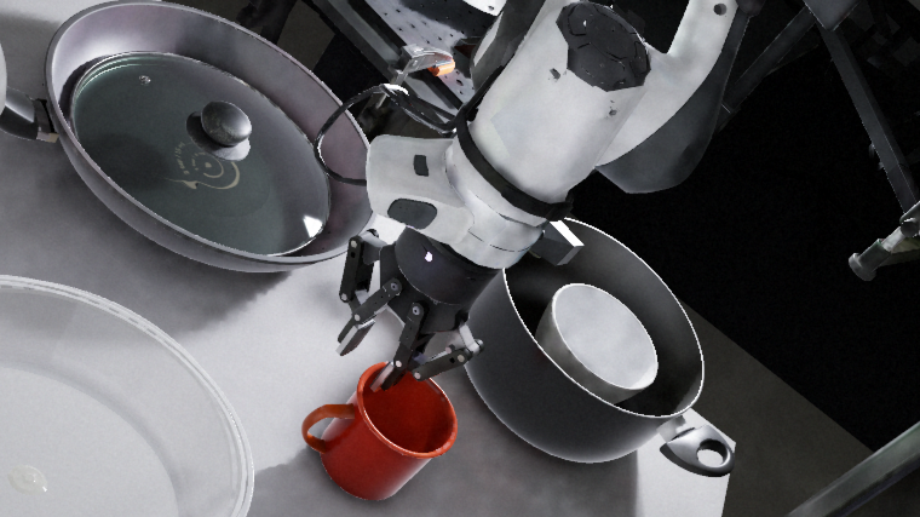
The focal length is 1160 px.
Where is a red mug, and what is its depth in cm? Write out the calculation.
Position in the image: (352, 454)
Edges: (327, 472), (439, 386)
Apparent size = sqrt((439 - 327)^2 + (472 - 386)^2) = 141 px
Real size: about 11.5 cm
Distance = focal length * real size / apparent size = 1160 * 11.5 / 141 = 94.6 cm
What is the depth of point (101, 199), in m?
0.95
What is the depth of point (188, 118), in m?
1.03
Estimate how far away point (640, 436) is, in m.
1.10
